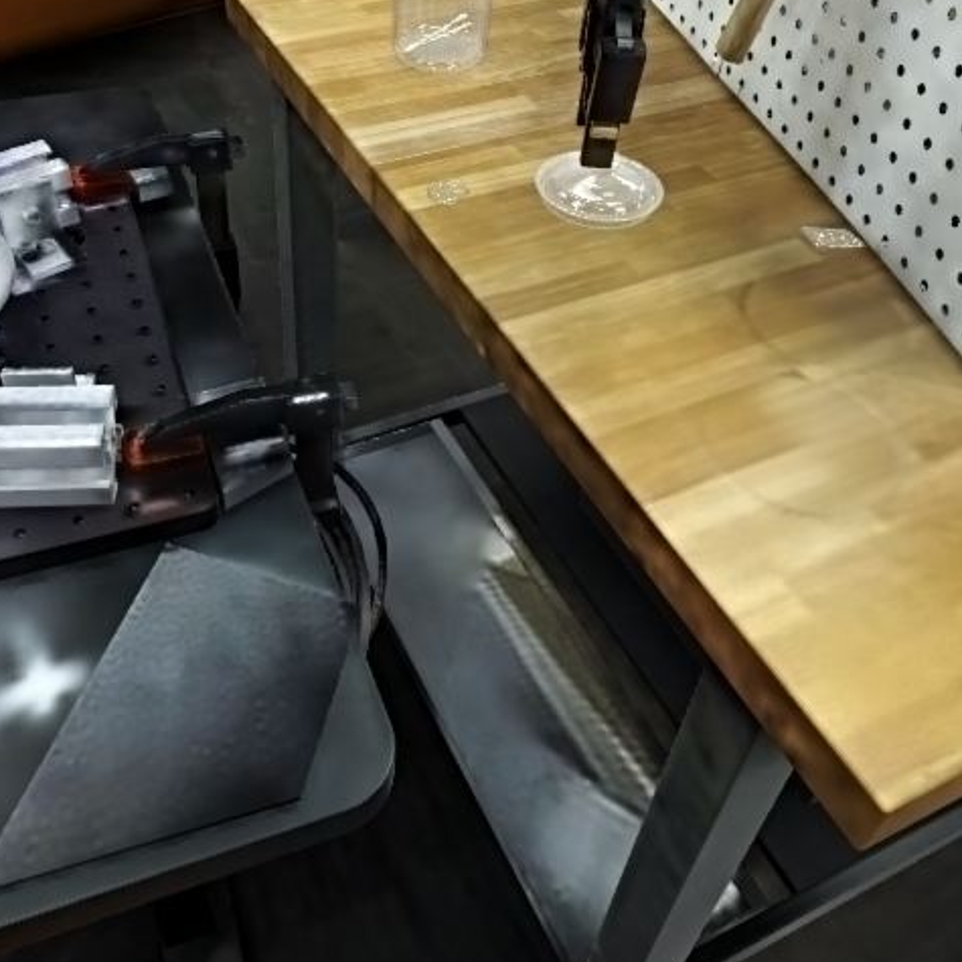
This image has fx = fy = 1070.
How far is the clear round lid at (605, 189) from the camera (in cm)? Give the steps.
True span ≈ 9.2 cm
Opposite edges: (537, 186), (663, 193)
Apparent span = √((663 − 537)² + (193 − 186)²) = 126 px
Distance = focal length × true span ÷ apparent span = 1070 × 9.2 ÷ 126 = 78.1 cm
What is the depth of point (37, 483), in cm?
48.0
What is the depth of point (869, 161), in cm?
74.4
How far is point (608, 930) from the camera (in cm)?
81.1
